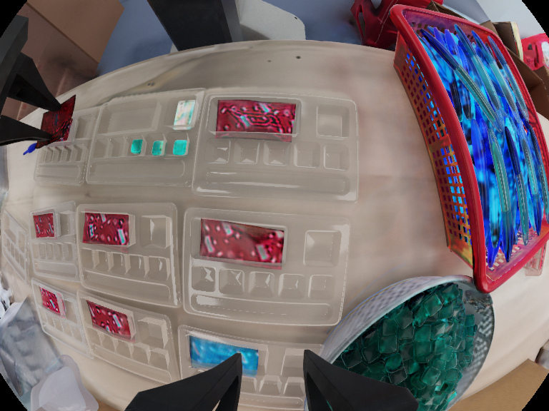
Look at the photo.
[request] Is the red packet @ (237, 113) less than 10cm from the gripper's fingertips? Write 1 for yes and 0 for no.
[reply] 0
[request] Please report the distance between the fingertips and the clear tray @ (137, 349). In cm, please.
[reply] 20.7
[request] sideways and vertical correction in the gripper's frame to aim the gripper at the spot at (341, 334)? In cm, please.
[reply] 6.1 right, then 2.5 down
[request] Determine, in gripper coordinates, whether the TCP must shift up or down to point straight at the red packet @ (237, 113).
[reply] up
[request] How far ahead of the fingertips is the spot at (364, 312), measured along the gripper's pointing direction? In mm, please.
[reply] 64
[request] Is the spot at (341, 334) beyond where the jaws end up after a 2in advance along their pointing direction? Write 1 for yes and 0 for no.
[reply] 1
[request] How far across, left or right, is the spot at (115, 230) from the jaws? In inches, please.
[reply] 6.7 left
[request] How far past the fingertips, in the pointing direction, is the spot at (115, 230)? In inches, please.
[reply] 3.5
